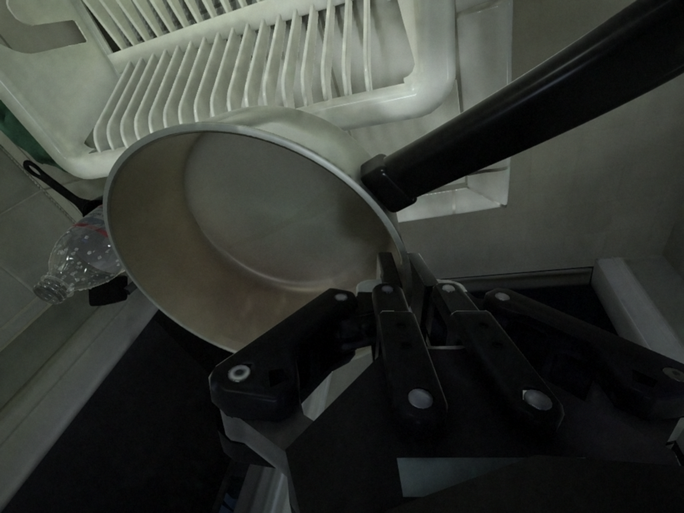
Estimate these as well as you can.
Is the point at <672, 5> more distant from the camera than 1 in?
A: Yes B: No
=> A: Yes
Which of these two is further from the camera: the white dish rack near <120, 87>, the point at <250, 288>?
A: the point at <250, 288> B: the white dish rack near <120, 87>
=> B: the white dish rack near <120, 87>
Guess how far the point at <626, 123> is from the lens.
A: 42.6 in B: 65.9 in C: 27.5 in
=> A: 42.6 in
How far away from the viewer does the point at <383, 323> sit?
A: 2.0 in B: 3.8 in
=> B: 3.8 in
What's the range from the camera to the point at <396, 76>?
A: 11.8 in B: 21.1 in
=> A: 11.8 in
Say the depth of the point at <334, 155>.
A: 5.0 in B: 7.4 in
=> A: 5.0 in
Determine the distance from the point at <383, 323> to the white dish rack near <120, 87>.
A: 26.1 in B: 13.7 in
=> B: 13.7 in
